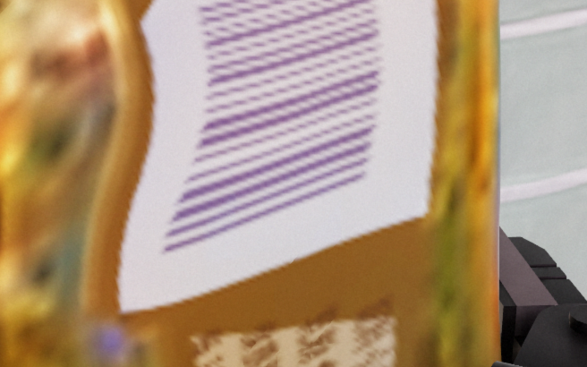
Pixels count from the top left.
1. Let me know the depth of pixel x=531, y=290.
12.2 centimetres
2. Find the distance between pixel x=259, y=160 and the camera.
10.9 centimetres
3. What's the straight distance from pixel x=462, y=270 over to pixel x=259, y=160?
2.6 centimetres
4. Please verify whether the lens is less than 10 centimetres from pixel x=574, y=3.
no
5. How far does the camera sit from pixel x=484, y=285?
11.1 centimetres
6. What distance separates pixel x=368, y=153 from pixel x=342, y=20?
1.5 centimetres
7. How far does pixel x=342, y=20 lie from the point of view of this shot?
10.5 centimetres
